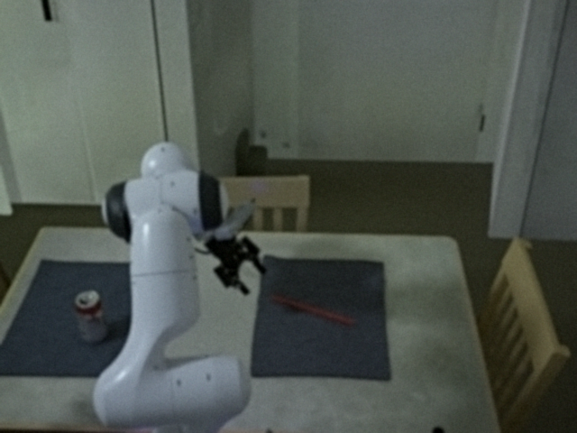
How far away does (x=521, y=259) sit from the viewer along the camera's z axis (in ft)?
6.412

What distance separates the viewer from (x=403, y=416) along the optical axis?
5.598ft

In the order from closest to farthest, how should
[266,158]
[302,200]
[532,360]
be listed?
[532,360] < [302,200] < [266,158]

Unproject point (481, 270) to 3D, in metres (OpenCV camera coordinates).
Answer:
(0.826, 0.229, 3.329)

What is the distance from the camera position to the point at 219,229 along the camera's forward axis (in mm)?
1798

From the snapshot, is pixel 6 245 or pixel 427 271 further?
pixel 6 245

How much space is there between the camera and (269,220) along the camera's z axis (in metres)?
3.640

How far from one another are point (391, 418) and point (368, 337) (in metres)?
0.252

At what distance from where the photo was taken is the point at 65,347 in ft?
6.173

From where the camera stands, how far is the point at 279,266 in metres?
2.139

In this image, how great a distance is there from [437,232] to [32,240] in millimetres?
1836

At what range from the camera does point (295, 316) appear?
6.466ft

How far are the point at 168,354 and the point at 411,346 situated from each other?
58.6cm

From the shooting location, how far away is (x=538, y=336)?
176.6 centimetres

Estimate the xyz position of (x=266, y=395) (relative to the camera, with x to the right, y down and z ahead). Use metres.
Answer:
(-0.050, 0.404, 1.757)

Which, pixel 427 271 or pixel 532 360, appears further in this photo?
pixel 427 271

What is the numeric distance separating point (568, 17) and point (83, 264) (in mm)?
1995
